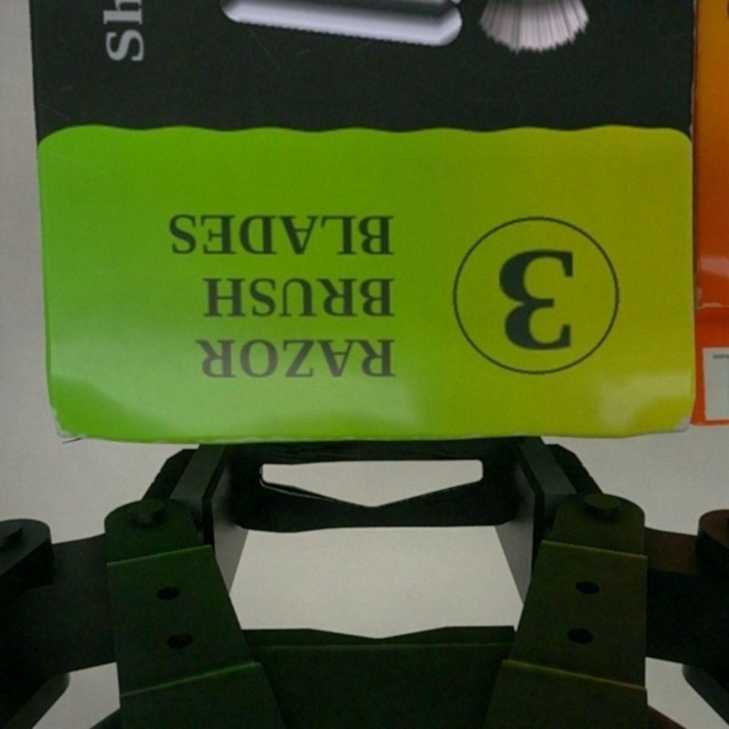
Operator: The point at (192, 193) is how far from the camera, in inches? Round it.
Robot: It's roughly 5 in from the lens.
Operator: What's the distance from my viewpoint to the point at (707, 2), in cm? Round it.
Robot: 15 cm or so.
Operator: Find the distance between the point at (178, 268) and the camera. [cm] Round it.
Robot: About 12 cm.
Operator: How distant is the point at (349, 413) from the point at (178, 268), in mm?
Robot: I get 33 mm.
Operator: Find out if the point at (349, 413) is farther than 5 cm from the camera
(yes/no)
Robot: yes
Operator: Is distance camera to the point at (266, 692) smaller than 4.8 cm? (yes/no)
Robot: no
